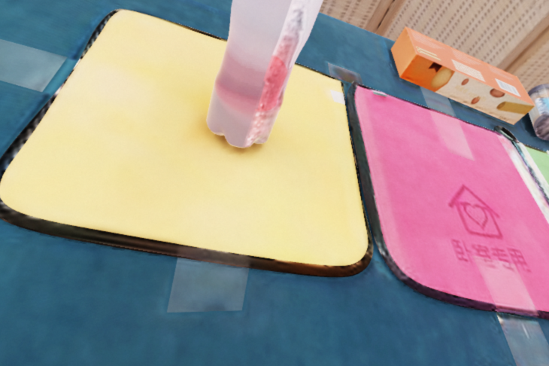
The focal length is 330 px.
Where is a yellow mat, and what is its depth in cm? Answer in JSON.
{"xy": [135, 138], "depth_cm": 28.6}
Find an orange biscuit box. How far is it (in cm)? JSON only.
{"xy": [413, 65], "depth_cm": 51.9}
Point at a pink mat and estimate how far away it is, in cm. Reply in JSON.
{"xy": [490, 218], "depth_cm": 39.5}
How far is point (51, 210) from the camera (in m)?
0.23
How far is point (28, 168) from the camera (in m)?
0.24
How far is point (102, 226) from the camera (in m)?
0.23
